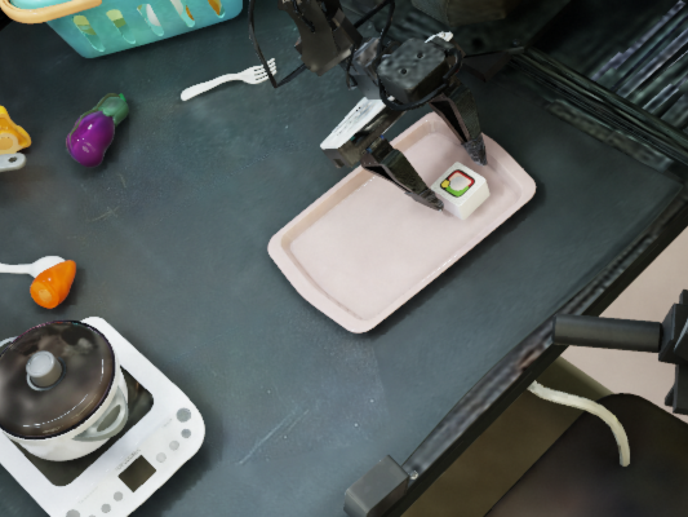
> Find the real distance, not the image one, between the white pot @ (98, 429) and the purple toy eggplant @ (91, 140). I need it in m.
0.37
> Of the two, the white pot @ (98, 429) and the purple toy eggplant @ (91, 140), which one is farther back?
purple toy eggplant
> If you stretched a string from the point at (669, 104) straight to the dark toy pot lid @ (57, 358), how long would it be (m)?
0.60
